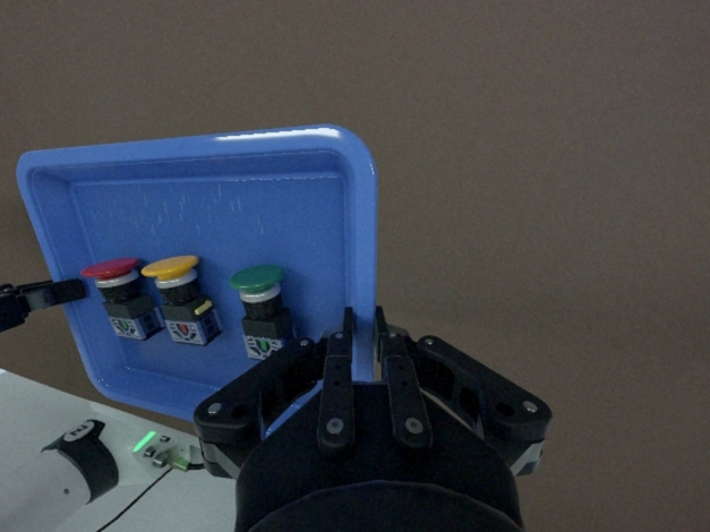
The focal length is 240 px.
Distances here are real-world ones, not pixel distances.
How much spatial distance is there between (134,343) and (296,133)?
308 millimetres

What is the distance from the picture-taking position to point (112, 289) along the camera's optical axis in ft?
0.694

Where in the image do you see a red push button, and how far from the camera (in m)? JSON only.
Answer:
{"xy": [127, 299], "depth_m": 0.222}

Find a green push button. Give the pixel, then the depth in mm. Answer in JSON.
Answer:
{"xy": [259, 341], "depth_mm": 192}

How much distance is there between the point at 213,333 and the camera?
220 mm

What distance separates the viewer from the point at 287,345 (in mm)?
124

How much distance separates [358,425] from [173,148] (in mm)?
205

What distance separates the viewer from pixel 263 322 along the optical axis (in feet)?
0.596

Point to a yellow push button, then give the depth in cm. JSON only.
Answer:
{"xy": [189, 317], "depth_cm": 20.1}

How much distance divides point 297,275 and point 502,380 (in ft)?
0.495

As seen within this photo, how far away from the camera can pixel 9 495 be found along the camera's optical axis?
0.320 m

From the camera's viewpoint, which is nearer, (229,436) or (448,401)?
(229,436)

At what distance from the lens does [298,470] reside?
0.230 feet

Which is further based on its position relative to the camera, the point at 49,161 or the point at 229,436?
the point at 49,161

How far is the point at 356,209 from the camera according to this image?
0.477 feet

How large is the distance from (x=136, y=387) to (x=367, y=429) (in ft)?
1.071

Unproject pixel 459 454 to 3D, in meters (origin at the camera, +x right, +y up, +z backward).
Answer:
(0.032, -0.059, -0.075)

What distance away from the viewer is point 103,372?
10.80 inches

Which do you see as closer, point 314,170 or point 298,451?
point 298,451

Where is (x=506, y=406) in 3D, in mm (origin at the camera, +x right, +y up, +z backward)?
(56, -52, -89)
